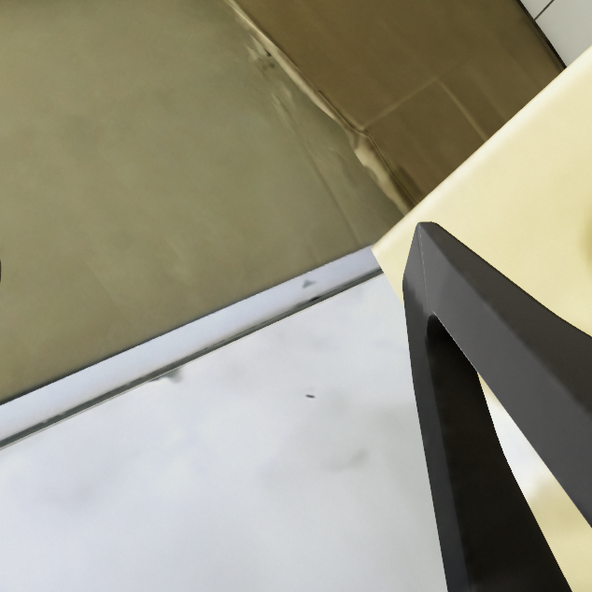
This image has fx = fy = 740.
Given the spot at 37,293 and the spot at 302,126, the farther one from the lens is the spot at 302,126.
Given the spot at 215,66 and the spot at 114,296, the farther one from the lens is the spot at 215,66.
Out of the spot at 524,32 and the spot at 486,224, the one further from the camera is the spot at 524,32.
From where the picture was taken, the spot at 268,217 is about 94.7 centimetres away.
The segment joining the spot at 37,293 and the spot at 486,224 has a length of 67.7 centimetres.
